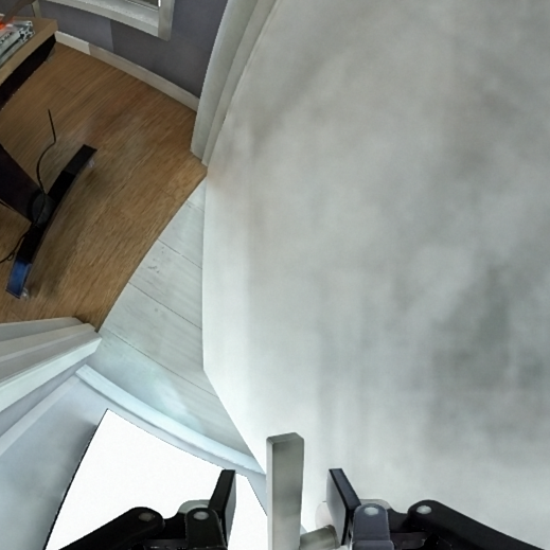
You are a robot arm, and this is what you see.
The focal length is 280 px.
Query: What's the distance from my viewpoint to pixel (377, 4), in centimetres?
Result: approx. 13.3 centimetres
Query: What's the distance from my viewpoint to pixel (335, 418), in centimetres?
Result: approx. 19.1 centimetres
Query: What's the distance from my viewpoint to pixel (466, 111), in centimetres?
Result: approx. 9.4 centimetres
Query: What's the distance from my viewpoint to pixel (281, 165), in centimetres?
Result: approx. 31.5 centimetres
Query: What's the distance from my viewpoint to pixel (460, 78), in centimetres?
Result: approx. 9.2 centimetres
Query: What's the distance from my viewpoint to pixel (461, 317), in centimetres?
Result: approx. 10.4 centimetres
